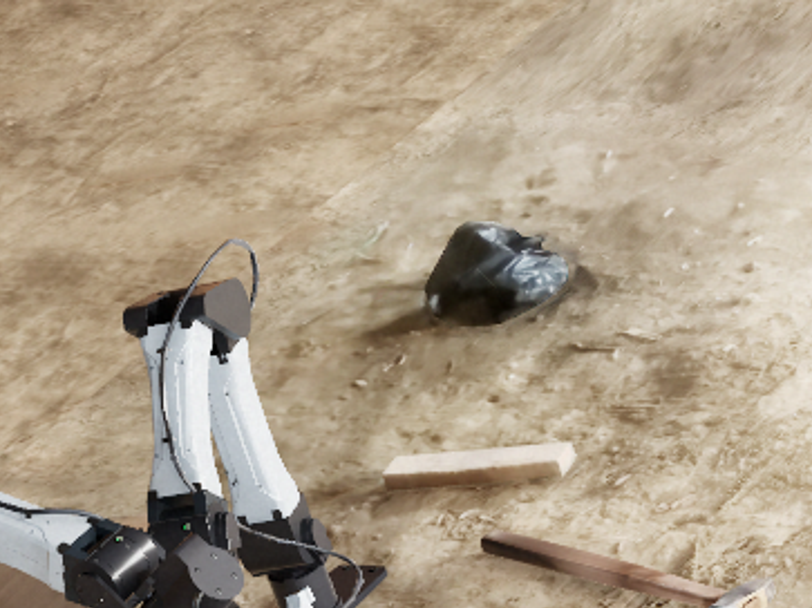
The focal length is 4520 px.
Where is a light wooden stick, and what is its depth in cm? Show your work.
Pixel: (546, 457)
Edges: (382, 474), (574, 458)
Size in the image = sqrt((574 - 382)^2 + (474 - 458)^2) = 193 px
Physical size ≈ 22.0 cm
Distance = focal length * physical size / size in the image = 4520 * 22.0 / 193 = 515.2 cm
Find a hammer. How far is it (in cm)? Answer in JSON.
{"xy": [754, 595], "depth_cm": 448.6}
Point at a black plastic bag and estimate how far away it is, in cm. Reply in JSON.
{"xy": [484, 262], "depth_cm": 535.0}
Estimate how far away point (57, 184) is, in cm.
627.5
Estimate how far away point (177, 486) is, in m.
4.501
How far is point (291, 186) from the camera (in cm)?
597.2
